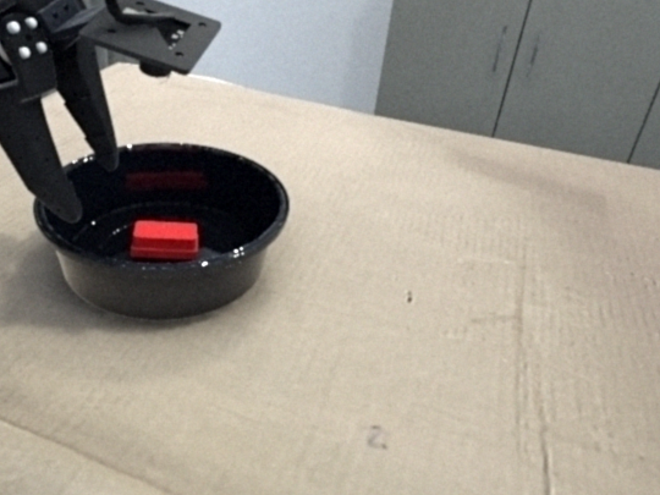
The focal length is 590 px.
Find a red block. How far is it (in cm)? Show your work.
Position in the image: (160, 237)
Endpoints: (133, 238), (197, 241)
Size in pixels = sqrt((197 - 133)^2 + (241 - 238)^2) = 64 px
Real size ≈ 3.7 cm
Distance from the camera = focal length * real size / size in pixels = 590 * 3.7 / 64 = 34.1 cm
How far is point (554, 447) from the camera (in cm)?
25.6
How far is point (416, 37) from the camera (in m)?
1.906
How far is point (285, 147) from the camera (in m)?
0.511
